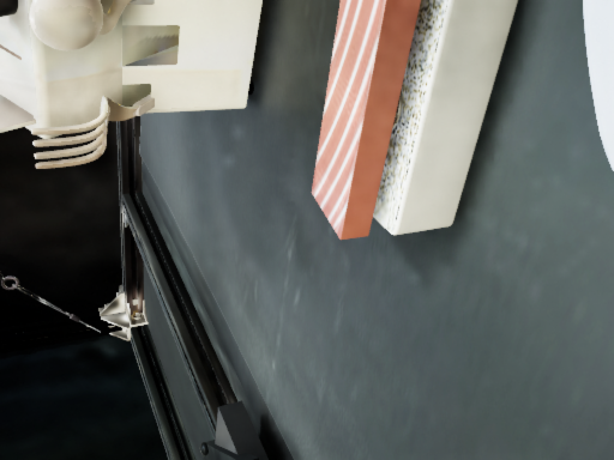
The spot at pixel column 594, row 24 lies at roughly 8.0cm from the camera.
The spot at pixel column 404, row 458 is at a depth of 23.5cm.
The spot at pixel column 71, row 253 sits 67.0cm from the camera.
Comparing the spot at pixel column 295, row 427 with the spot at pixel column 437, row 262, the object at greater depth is the spot at pixel column 295, row 427.
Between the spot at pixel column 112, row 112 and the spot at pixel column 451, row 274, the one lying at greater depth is the spot at pixel column 112, row 112.
